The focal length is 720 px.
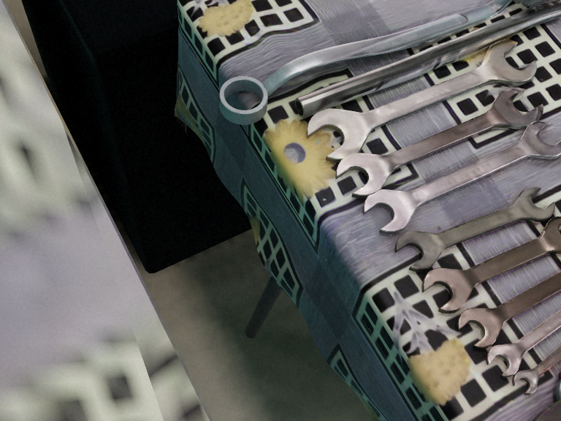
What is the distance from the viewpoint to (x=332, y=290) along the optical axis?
0.593m

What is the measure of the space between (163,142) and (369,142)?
41.8cm

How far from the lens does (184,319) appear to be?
47.73 inches

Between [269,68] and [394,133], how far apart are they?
12.2 centimetres

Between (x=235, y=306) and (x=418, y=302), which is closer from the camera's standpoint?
(x=418, y=302)

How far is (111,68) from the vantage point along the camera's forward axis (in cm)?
78.0

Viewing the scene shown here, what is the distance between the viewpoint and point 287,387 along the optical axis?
1166 millimetres

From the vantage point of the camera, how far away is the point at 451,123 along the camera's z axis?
23.83 inches

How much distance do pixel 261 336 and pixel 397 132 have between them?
68.0 cm

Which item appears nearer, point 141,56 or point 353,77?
point 353,77

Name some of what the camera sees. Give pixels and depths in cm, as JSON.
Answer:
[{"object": "steel tube", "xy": [408, 66], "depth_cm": 61.1}, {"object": "large silver ring spanner", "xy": [333, 56], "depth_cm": 59.8}]

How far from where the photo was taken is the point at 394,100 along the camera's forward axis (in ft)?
2.011

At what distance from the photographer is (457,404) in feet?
1.613

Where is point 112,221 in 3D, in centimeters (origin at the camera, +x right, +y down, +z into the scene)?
(-30.9, 1.9, 131.9)

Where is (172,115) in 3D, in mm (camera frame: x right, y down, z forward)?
(-136, -119, 905)

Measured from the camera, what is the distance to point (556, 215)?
570 millimetres

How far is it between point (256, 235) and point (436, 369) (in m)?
0.266

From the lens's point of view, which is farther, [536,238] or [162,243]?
[162,243]
